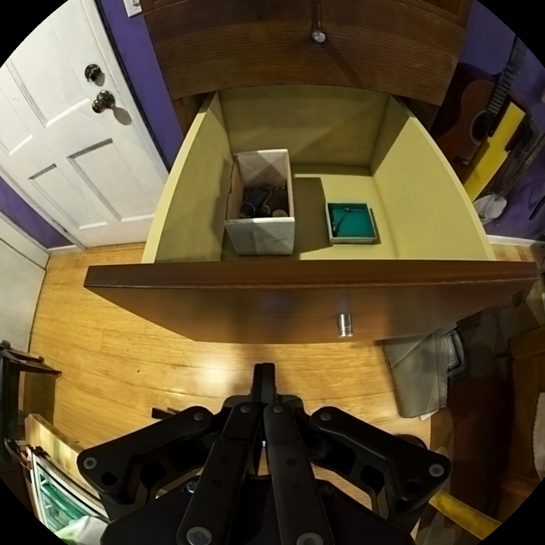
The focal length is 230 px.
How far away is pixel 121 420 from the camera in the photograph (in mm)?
878

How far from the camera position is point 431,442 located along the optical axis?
747mm

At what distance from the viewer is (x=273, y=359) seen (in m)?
1.00

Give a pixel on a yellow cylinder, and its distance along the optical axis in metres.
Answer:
[492, 145], 0.264 metres

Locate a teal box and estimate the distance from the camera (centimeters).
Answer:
[349,227], 35.6 centimeters

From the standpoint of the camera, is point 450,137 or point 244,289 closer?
point 244,289

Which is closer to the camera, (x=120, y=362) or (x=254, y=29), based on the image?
(x=254, y=29)

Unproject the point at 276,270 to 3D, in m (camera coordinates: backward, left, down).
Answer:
(-0.116, -0.002, -0.001)

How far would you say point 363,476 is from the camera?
0.06m

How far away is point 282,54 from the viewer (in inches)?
6.81

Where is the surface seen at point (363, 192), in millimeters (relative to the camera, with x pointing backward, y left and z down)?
(-389, -166, -145)

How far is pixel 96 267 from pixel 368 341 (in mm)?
1097

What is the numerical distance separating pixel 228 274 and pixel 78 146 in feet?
3.35

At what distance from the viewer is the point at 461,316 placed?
20.1 cm

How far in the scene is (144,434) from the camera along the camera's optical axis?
0.204 feet

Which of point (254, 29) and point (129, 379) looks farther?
point (129, 379)

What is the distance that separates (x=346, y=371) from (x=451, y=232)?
3.005 feet

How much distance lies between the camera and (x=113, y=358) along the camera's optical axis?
102.2 cm

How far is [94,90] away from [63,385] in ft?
5.21
